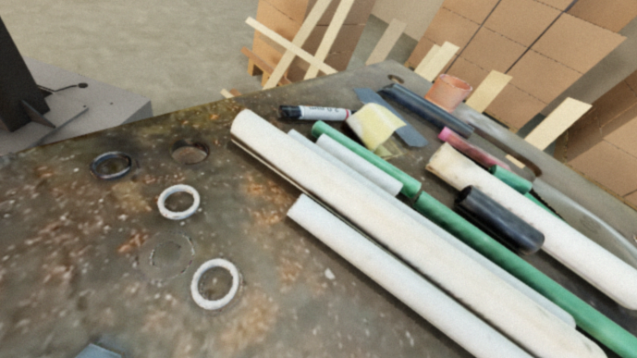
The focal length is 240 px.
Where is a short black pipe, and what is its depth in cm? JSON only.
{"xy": [527, 245], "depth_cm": 22.3}
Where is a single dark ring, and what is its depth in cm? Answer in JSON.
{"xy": [106, 177], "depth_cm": 17.2}
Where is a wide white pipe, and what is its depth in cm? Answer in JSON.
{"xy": [580, 248], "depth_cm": 22.5}
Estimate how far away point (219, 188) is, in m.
0.197
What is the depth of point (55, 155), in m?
0.178
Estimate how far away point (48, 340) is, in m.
0.115
